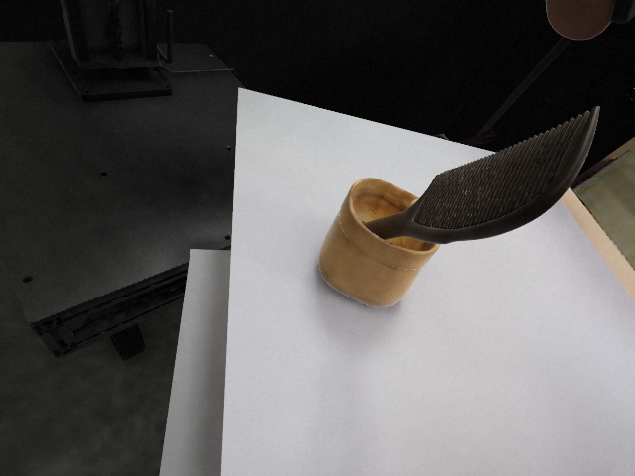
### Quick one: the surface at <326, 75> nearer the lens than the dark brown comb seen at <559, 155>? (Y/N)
N

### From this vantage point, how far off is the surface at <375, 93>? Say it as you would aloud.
one thousand three hundred ninety-three millimetres

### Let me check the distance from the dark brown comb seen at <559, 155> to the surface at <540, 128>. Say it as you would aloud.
one thousand four hundred eighty-one millimetres

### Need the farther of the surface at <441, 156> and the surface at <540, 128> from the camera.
the surface at <540, 128>

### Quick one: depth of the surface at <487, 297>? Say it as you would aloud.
three hundred thirty-one millimetres

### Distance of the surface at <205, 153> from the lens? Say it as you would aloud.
six hundred forty-four millimetres

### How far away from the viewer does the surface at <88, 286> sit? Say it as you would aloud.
four hundred thirty millimetres

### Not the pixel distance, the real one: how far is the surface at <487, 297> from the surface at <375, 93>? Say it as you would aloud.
one thousand two hundred fifty-six millimetres

